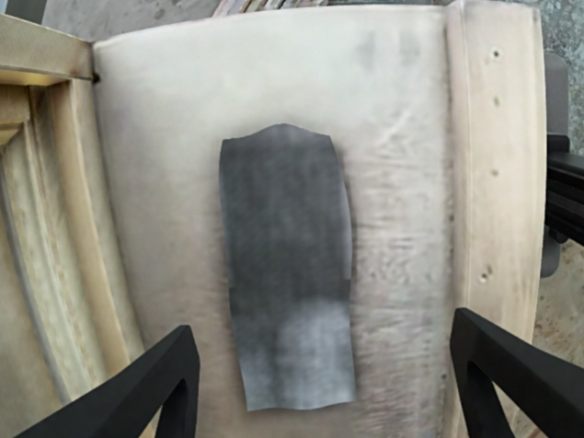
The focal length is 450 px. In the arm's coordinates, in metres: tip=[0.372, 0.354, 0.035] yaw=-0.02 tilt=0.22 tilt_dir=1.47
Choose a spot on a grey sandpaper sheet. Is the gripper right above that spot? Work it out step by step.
Grey sandpaper sheet: at (274, 228)
Spot straight below the gripper: (315, 267)
Gap right in the picture ≈ -0.014 m
Gap up in the picture ≈ 0.016 m
Picture right, in the arm's axes = (cos(yaw), sin(yaw)) = (cos(-0.02), sin(-0.02)) = (1.000, -0.020)
Picture up, in the arm's axes = (-sin(yaw), cos(yaw)) = (0.020, 1.000)
Move = gap right × picture right + gap up × picture up = -0.014 × (1.000, -0.020) + 0.016 × (0.020, 1.000) = (-0.014, 0.016) m
Target = tip + move = (0.372, 0.354) + (-0.014, 0.016) = (0.358, 0.370) m
Length of the move = √((-0.014)² + 0.016²) = 0.021 m
Lined up (within 0.02 m)? 0.021 ≥ 0.02, so no
